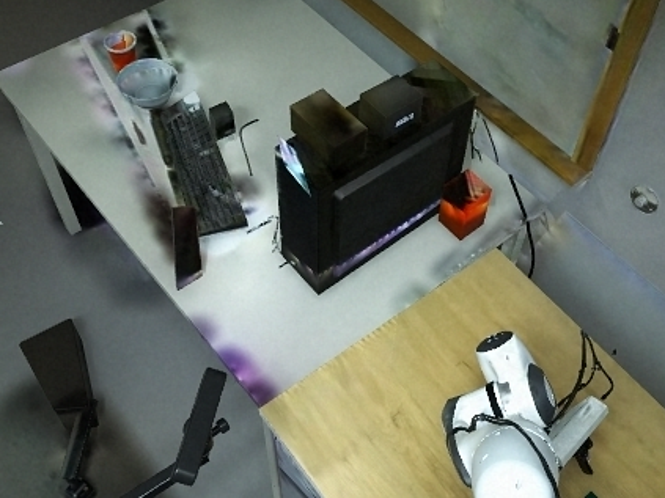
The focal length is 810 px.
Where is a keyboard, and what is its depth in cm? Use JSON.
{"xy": [192, 139], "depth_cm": 216.7}
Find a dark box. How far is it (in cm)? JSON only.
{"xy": [316, 124], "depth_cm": 162.5}
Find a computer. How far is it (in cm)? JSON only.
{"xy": [384, 176], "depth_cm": 174.3}
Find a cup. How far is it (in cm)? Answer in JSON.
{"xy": [118, 47], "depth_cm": 228.9}
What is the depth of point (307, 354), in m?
1.838
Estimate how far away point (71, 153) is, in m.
2.145
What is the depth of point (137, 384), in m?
2.544
